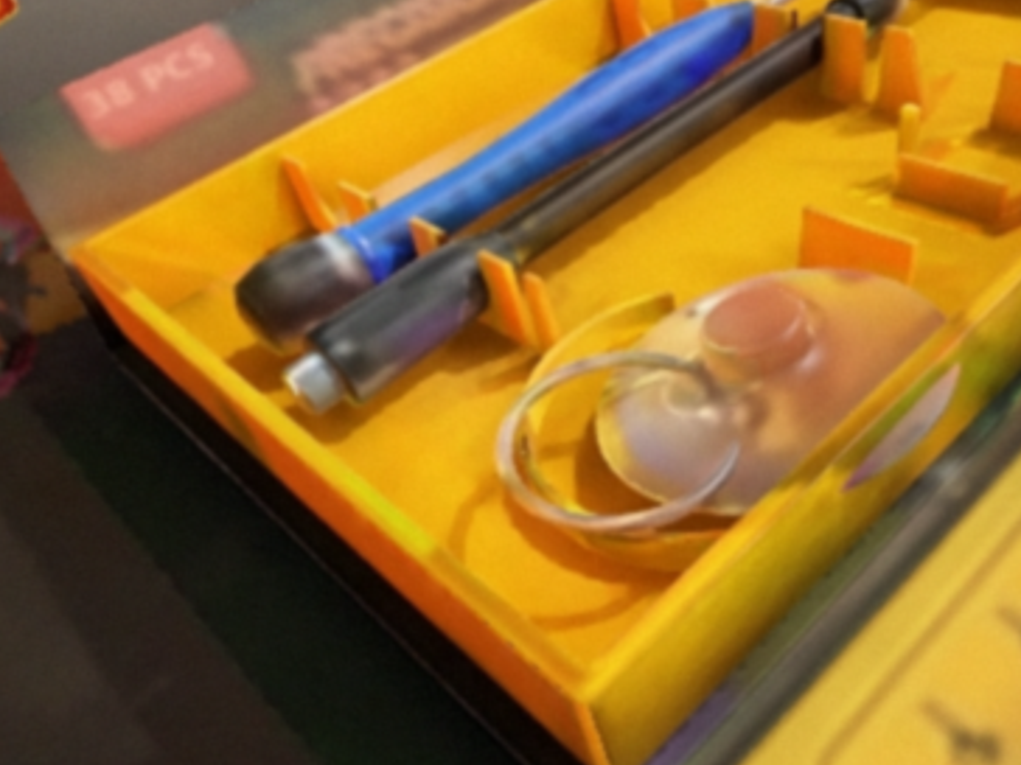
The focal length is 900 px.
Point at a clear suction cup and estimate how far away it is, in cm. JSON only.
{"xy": [713, 371], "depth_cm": 8.4}
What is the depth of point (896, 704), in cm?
7.2
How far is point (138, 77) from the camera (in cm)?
12.5
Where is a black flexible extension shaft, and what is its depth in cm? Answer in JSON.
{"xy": [433, 306], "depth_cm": 10.3}
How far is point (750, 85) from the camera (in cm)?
12.7
